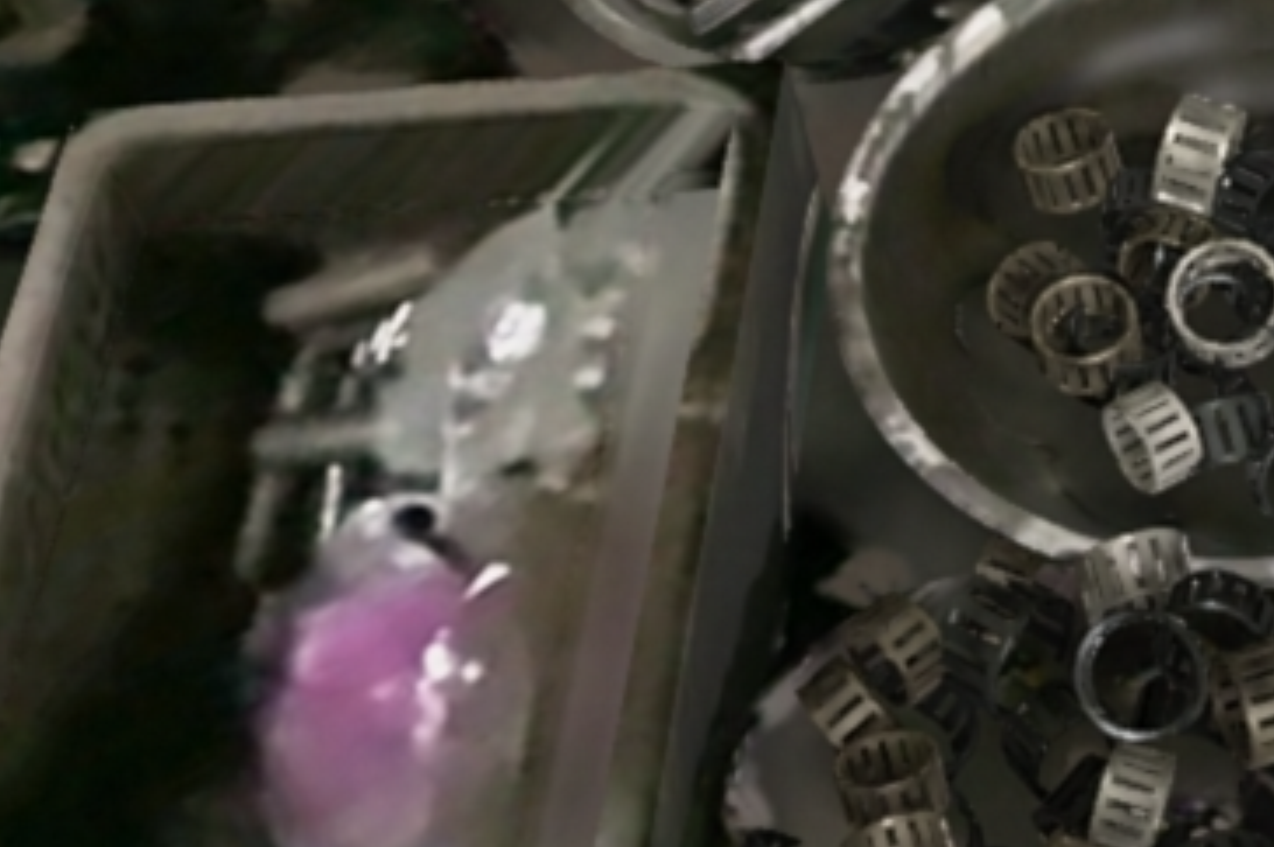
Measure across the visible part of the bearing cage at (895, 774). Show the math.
Real size: about 2.5 cm
Opposite edges: (837, 786), (940, 765)
Apparent size = sqrt((940 - 837)^2 + (786 - 765)^2) = 105 px
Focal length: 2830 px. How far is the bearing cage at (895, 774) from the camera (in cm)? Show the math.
Depth = focal length * real size / apparent size = 2830 * 2.5 / 105 = 67.4 cm
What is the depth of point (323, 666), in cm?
75.7
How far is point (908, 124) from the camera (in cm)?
84.6
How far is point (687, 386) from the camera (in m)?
0.750
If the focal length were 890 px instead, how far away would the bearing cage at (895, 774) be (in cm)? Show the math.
Depth = focal length * real size / apparent size = 890 * 2.5 / 105 = 21.2 cm
